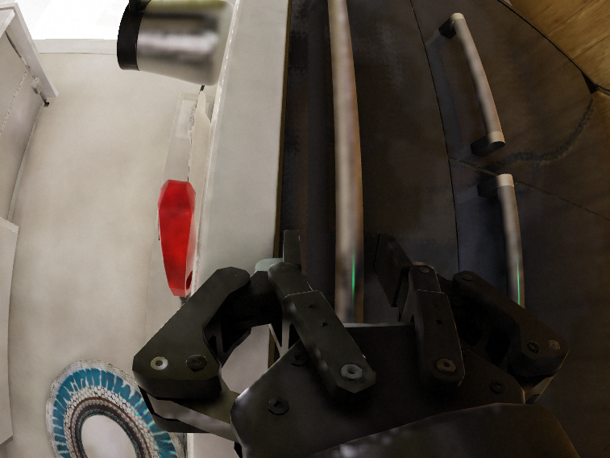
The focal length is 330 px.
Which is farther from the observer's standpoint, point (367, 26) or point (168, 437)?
point (168, 437)

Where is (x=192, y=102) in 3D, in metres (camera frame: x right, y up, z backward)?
(-0.311, 0.356, -0.831)

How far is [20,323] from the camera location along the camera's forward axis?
579 mm

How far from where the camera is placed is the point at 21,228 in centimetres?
62.7

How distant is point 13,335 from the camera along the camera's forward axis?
564 mm

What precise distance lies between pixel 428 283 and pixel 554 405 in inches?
13.06

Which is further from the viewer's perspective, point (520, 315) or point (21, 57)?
point (21, 57)

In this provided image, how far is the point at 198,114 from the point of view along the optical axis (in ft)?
1.066

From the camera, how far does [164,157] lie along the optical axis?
2.648ft

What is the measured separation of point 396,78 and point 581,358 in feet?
1.332

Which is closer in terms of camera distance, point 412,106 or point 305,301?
point 305,301

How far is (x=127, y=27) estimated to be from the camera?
0.380m

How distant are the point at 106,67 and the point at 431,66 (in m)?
0.952

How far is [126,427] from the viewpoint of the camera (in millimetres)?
525

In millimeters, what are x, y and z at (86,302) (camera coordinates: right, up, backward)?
(-528, -181, -661)

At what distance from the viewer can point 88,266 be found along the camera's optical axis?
0.681 meters

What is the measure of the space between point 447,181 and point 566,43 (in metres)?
0.955

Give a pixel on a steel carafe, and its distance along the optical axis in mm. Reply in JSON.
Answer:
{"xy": [180, 18], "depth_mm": 398}
